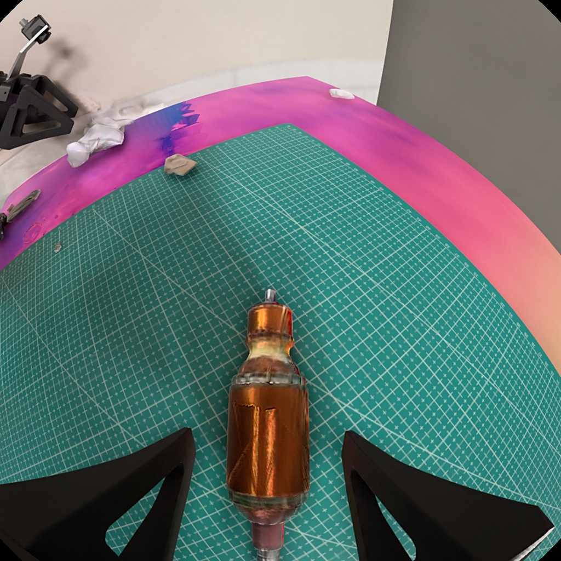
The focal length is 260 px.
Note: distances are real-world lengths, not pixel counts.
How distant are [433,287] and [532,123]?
501mm

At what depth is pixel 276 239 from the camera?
16.3cm

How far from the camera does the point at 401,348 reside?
124mm

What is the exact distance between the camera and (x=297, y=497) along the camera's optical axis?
2.67 inches

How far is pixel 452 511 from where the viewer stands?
1.06 inches

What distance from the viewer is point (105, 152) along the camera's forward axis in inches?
10.18

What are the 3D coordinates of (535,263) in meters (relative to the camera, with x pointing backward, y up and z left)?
(-0.160, 0.015, -0.234)

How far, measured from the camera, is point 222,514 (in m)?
0.081

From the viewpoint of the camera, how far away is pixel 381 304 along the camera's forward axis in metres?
0.138

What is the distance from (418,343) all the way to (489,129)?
0.553 metres

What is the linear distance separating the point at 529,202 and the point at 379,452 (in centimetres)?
60.8

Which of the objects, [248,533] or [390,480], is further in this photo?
[248,533]

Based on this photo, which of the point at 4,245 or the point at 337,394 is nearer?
the point at 337,394

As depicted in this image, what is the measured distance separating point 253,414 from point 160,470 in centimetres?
3.6

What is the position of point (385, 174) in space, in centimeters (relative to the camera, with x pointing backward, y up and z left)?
(-21.2, 9.6, -9.5)

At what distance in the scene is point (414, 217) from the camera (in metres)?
0.176

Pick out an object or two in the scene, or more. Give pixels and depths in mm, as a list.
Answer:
- orange copper wound rotor [276,481]: 68 mm
- beige scrap [175,166]: 196 mm
- black car keys [15,212]: 202 mm
- crumpled white tissue [113,131]: 251 mm

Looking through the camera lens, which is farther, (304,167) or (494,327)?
(304,167)
